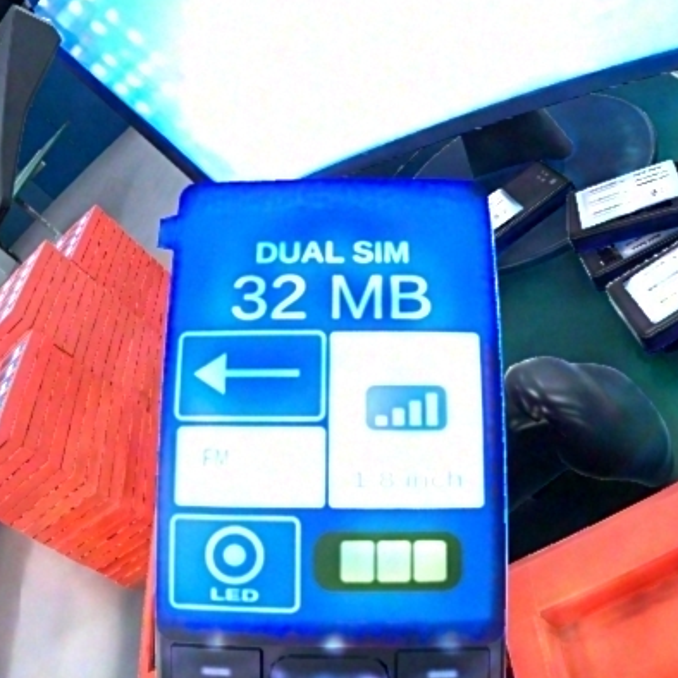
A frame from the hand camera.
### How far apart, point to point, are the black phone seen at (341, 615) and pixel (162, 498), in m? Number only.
0.028

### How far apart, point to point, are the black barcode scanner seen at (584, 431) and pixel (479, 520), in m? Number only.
0.173

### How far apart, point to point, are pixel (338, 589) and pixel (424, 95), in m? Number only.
0.376

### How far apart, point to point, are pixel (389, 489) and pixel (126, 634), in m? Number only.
1.860

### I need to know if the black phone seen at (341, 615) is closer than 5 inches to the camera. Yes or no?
yes

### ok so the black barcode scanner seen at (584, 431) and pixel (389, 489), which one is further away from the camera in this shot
black barcode scanner seen at (584, 431)

